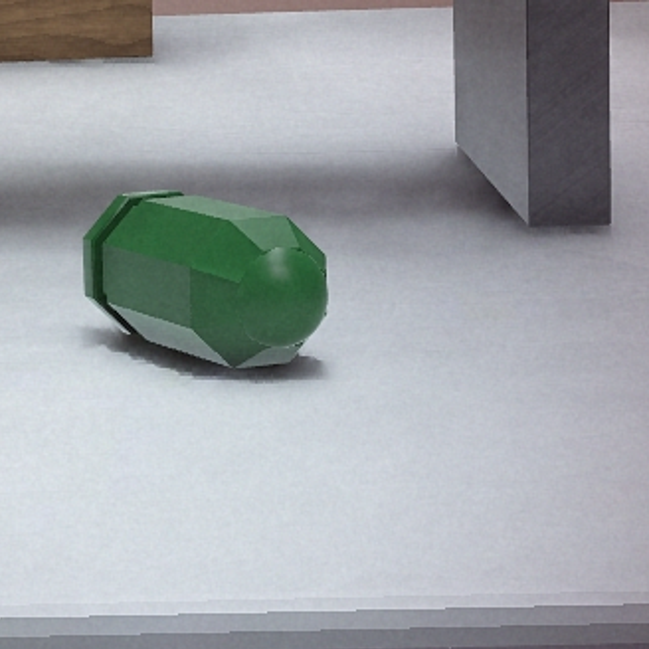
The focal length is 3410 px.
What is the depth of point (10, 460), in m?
0.342
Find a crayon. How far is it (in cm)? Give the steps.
Location: (240, 297)
Edges: (187, 351), (221, 202)
Apparent size = √((221 - 187)² + (351 - 202)²) = 153 px
True size ≈ 1.8 cm
Distance = focal length × true size / apparent size = 3410 × 1.8 / 153 = 40.1 cm
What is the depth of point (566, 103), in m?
0.494
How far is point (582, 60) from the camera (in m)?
0.493
